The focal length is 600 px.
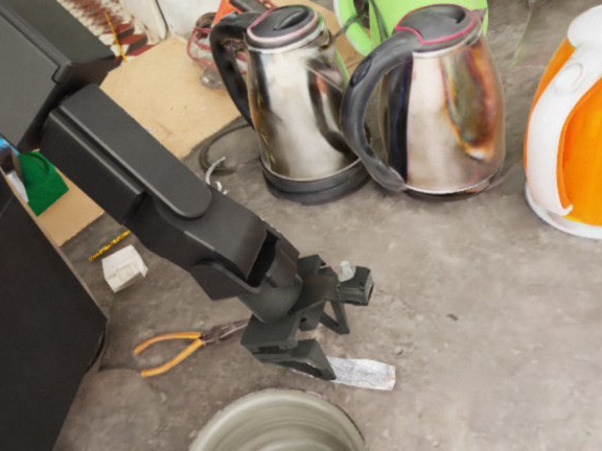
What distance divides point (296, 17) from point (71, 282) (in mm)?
407

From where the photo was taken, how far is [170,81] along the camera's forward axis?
1153 mm

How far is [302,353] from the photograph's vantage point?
56.0 centimetres

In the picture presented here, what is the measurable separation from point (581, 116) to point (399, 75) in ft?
0.627

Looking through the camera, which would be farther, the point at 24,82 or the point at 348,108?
the point at 348,108

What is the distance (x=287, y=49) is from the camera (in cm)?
70.7

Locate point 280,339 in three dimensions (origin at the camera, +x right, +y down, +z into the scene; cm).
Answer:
(-1.9, 10.3, 54.5)

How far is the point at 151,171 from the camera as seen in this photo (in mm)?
497

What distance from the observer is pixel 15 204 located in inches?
22.09

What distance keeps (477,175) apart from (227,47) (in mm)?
372

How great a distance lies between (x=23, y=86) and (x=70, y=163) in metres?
0.074

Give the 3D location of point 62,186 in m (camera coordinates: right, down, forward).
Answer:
(-0.390, -0.064, 0.963)

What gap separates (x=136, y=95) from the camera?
114.7 centimetres

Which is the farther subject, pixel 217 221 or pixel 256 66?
pixel 256 66

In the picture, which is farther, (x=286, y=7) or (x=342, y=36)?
(x=342, y=36)

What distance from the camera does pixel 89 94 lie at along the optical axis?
0.501m

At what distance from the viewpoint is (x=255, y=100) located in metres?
0.767
